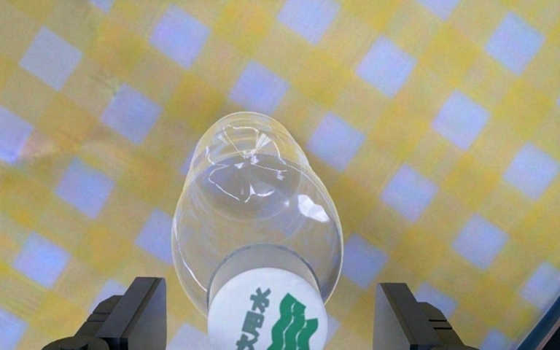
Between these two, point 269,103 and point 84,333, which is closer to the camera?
point 84,333

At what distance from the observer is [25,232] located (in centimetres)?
35.9

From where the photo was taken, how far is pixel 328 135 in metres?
0.350

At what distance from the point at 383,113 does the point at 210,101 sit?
101 mm

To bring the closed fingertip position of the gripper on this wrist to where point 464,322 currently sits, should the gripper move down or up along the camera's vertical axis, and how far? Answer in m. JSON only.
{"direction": "down", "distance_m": 0.056}

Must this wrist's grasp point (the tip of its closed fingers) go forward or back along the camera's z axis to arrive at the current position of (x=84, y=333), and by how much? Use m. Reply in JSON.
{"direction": "back", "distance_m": 0.025}

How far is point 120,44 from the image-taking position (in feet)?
1.113

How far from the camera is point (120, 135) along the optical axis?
34.9cm

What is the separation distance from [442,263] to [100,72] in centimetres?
23.4

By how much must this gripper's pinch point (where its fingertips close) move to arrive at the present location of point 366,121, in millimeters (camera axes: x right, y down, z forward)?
(53, -68, 198)

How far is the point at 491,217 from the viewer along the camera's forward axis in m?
0.360

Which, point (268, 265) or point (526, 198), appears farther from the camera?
point (526, 198)

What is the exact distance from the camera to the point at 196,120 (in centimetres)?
34.7

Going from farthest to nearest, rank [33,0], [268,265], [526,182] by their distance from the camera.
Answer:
1. [526,182]
2. [33,0]
3. [268,265]

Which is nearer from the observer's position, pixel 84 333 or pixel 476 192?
pixel 84 333

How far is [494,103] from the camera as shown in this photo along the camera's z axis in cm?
34.7

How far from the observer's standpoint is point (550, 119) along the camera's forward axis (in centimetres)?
34.9

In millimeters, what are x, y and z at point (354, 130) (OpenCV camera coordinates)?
(43, -26, 349)

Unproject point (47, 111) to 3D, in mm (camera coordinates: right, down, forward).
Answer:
(-136, -37, 346)

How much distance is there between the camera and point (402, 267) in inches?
14.37

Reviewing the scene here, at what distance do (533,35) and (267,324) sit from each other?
27.1 cm

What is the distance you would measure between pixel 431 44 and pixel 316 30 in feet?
0.217

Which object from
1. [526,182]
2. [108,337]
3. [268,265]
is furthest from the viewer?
[526,182]

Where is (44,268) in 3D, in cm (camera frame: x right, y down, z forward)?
(-14.4, 5.7, 36.3)

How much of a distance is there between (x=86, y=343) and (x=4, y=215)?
282mm

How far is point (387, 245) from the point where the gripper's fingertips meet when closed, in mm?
222

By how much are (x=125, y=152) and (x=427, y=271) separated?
0.646 ft
